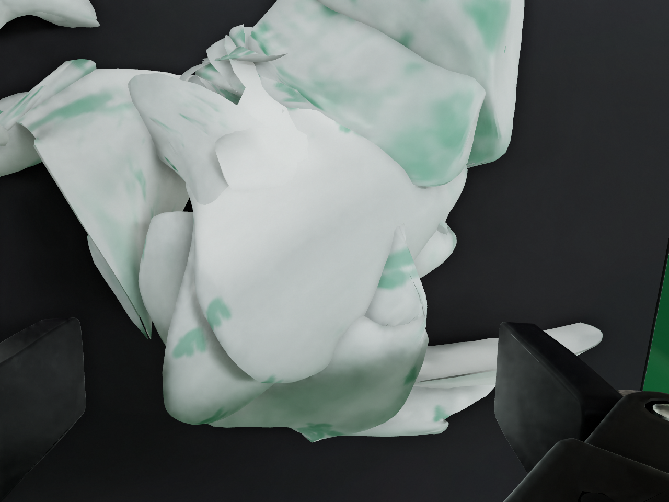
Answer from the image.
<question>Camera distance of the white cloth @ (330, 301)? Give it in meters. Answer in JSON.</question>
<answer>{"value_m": 0.096}</answer>
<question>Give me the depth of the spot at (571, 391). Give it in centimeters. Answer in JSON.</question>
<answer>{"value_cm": 7.4}</answer>
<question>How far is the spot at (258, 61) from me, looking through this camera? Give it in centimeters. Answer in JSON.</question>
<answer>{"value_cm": 11.7}</answer>
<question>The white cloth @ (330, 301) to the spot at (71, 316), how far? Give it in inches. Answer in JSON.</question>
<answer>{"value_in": 3.1}</answer>
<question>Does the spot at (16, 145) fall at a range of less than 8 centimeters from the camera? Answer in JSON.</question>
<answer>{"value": false}</answer>
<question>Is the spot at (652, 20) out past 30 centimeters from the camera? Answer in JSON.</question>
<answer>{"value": false}</answer>
